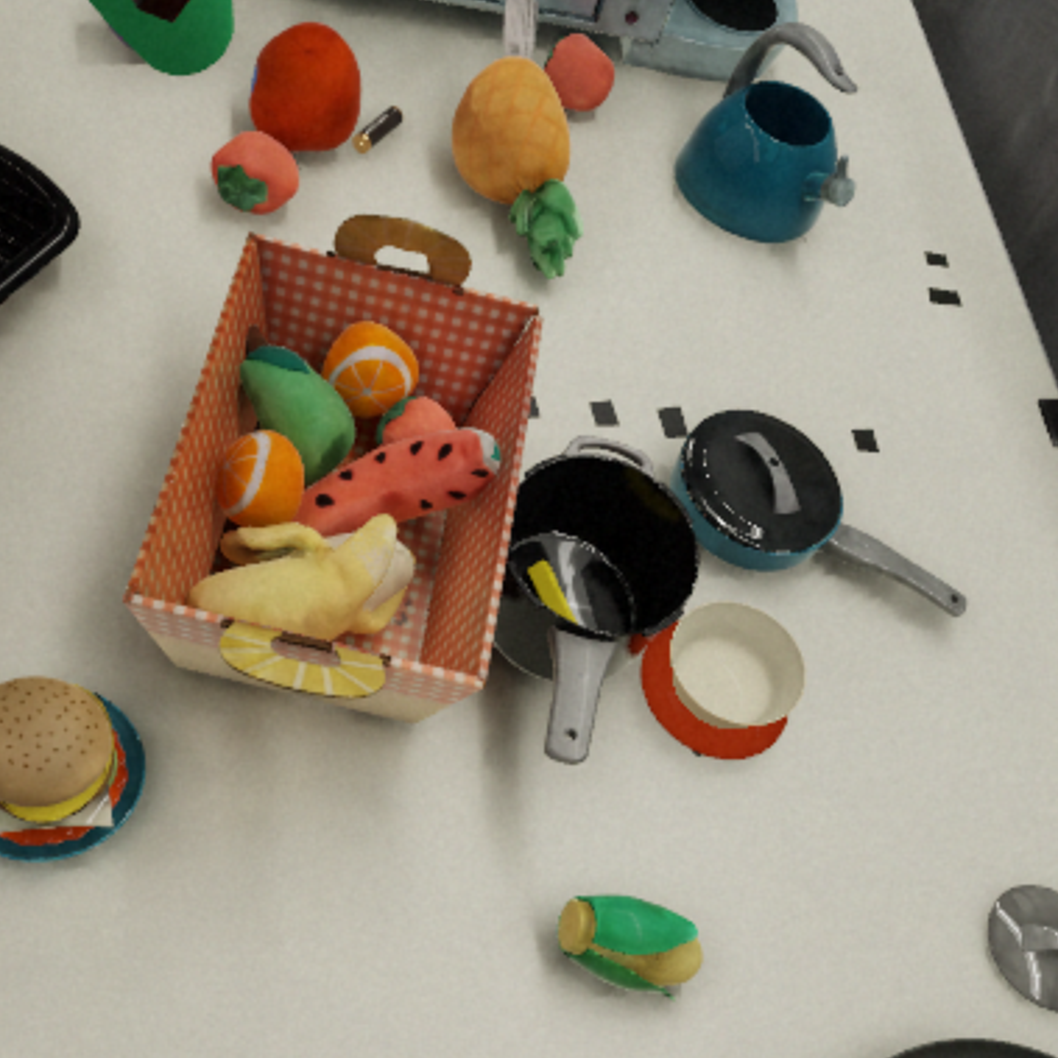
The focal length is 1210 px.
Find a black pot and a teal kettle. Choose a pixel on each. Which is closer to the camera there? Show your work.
Black pot: at (609, 531), depth ≈ 74.5 cm
Teal kettle: at (763, 157), depth ≈ 90.3 cm
Compare the depths: 74.5 < 90.3
Answer: black pot
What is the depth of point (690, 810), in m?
0.697
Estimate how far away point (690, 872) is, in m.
0.679
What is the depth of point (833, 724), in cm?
74.8
